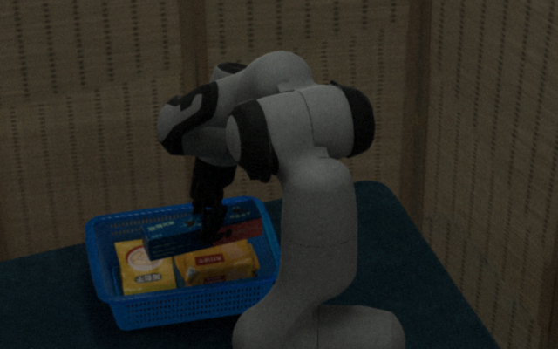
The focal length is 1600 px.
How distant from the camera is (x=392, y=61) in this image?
3.679 m

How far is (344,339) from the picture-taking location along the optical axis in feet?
7.666

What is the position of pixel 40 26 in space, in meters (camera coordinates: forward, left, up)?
(3.502, 0.522, 0.323)

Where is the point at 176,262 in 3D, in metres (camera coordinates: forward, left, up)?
(2.977, 0.191, -0.163)

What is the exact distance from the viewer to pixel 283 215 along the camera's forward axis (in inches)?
89.57

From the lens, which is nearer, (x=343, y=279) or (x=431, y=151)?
(x=343, y=279)

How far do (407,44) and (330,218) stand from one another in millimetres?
1479

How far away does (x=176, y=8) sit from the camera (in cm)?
354.2

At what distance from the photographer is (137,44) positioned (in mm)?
3574

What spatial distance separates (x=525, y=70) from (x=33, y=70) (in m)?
1.082

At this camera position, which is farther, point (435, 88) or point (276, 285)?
point (435, 88)

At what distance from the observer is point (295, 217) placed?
7.384 feet

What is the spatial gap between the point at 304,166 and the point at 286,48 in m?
1.410

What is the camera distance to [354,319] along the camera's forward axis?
7.711 ft

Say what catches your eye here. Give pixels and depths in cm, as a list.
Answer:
- long blue box [235, 229]: 289.3 cm

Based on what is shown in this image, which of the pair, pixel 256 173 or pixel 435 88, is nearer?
pixel 256 173

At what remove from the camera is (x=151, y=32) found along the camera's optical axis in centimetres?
356.5

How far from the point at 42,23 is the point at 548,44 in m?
1.095
